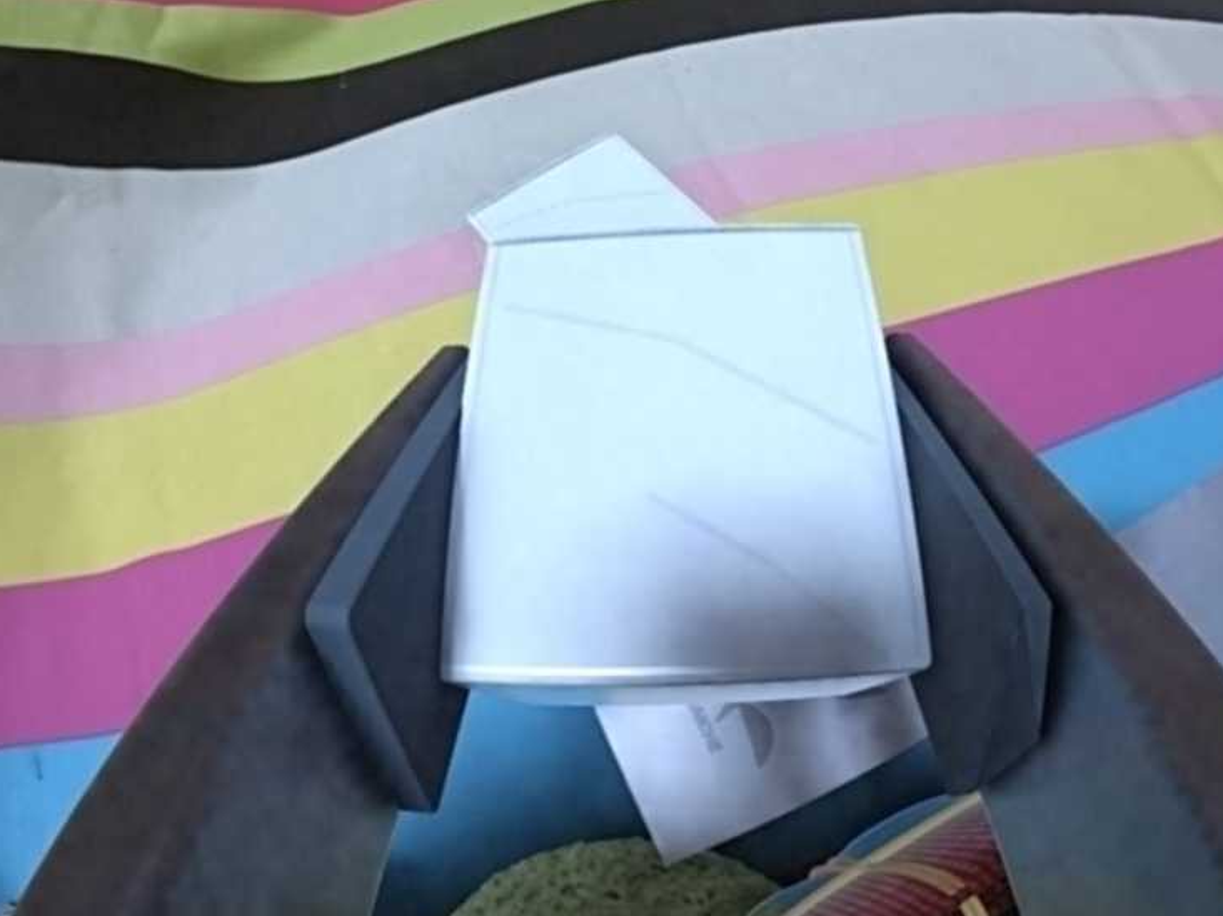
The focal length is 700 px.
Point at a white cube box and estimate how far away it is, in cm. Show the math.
Pixel: (756, 526)
Edge pixels: (455, 473), (905, 457)
Span in the image = √((905 - 455)² + (473 - 457)²) = 450 px
Real span ≈ 3.9 cm
Distance from the camera = focal length × real span / span in the image = 700 × 3.9 / 450 = 6.1 cm
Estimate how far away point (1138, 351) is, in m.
0.165
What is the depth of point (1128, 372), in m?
0.162
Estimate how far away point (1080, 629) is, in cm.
3.4
